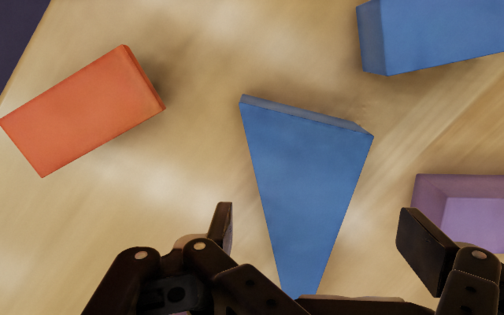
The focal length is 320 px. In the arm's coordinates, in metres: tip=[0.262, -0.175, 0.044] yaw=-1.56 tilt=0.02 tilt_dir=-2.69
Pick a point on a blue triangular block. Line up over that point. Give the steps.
Blue triangular block: pixel (326, 158)
Going straight down, the gripper lands at: (305, 198)
Error right in the image: about 0.009 m
Error up in the image: about 0.024 m
Image right, in the arm's axes = (cos(yaw), sin(yaw)) = (cos(-1.56), sin(-1.56)) = (0.011, -1.000)
Image up, in the arm's axes = (-sin(yaw), cos(yaw)) = (1.000, 0.011)
Move = error right * image right + error up * image up = 0.009 * (0.011, -1.000) + 0.024 * (1.000, 0.011) = (0.024, -0.009) m
Goal = tip + move = (0.262, -0.175) + (0.024, -0.009) = (0.286, -0.184) m
Distance to move = sqrt(0.024^2 + (-0.009)^2) = 0.026 m
Lined up before the move (within 0.02 m)? 0.026 >= 0.02, so no
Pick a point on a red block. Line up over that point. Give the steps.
Red block: pixel (38, 126)
Going straight down, the gripper lands at: (305, 198)
Error right in the image: about -0.140 m
Error up in the image: about 0.039 m
Image right, in the arm's axes = (cos(yaw), sin(yaw)) = (cos(-1.56), sin(-1.56)) = (0.011, -1.000)
Image up, in the arm's axes = (-sin(yaw), cos(yaw)) = (1.000, 0.011)
Move = error right * image right + error up * image up = -0.140 * (0.011, -1.000) + 0.039 * (1.000, 0.011) = (0.037, 0.140) m
Goal = tip + move = (0.262, -0.175) + (0.037, 0.140) = (0.299, -0.035) m
Distance to move = sqrt(0.037^2 + 0.140^2) = 0.145 m
Lined up before the move (within 0.02 m)? 0.145 >= 0.02, so no
